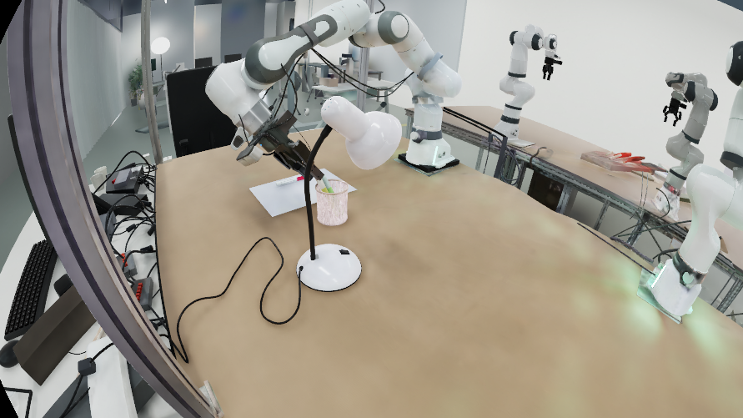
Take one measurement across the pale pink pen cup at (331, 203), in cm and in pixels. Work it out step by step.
True span ≈ 13.0 cm
Edges: (331, 178), (331, 226)
Span in the image = 226 - 178 = 48 px
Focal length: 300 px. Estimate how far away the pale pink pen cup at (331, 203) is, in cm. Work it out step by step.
Depth = focal length × true span / span in the image = 300 × 13.0 / 48 = 81.2 cm
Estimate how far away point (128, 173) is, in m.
0.81
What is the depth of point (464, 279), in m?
0.64
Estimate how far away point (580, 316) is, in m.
0.55
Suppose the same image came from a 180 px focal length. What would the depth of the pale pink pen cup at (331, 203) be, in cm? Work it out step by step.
Depth = focal length × true span / span in the image = 180 × 13.0 / 48 = 48.8 cm
